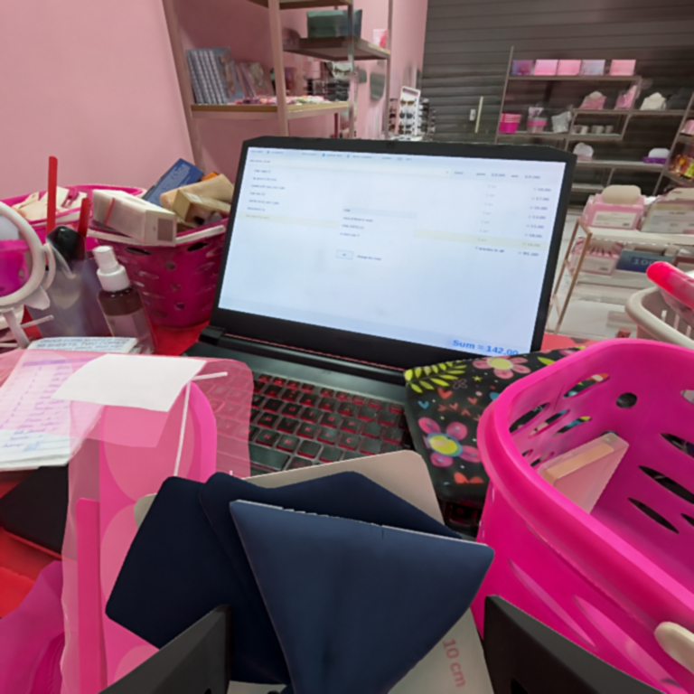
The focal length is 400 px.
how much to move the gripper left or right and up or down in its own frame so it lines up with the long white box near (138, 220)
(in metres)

left by 0.22 meters, up by 0.16 meters

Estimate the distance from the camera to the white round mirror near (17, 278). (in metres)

0.37 meters

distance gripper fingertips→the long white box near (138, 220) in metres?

0.43 meters

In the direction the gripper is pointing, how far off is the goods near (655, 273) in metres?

0.24 meters

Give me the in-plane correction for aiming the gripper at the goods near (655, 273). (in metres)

right by 0.24 meters, up by 0.10 meters

